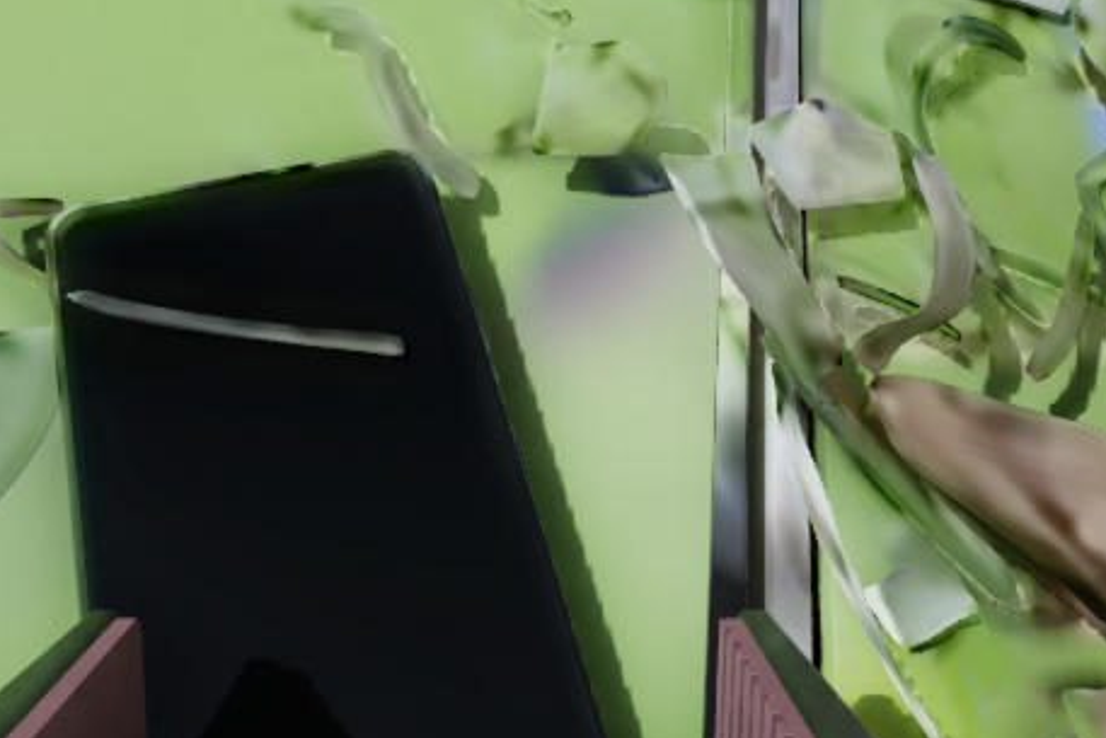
From the image, the width of the light green scrap at (615, 76) is estimated at three centimetres.
The depth of the light green scrap at (615, 76) is nineteen centimetres.
